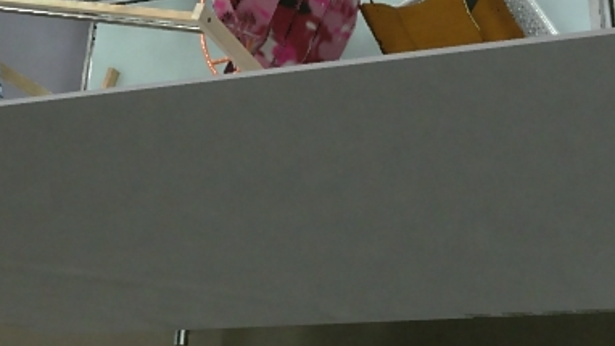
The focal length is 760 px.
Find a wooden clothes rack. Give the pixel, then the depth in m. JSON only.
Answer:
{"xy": [213, 31], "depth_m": 0.992}

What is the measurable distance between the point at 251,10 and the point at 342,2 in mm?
359

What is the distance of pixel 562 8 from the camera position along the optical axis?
1461 mm

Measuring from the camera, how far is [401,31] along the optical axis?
138.7 cm

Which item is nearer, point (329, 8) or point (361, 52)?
point (329, 8)

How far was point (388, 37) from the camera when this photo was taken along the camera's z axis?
1367mm

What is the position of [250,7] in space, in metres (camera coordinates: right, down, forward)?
(-0.084, -0.247, 1.153)

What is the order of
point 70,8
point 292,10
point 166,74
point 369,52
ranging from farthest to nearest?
point 166,74 > point 369,52 > point 292,10 > point 70,8

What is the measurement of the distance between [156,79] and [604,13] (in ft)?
3.153

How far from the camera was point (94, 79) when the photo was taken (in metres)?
1.790

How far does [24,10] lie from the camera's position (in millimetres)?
1130

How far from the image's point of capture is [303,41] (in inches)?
55.51

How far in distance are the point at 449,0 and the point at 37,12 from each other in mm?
703

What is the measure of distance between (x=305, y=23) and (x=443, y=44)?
25.5cm

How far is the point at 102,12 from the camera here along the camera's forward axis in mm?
1036

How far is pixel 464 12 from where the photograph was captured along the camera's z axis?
139.1cm

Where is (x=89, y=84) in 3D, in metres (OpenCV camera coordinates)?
(-0.487, -0.200, 1.790)

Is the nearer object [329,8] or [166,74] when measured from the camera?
[329,8]
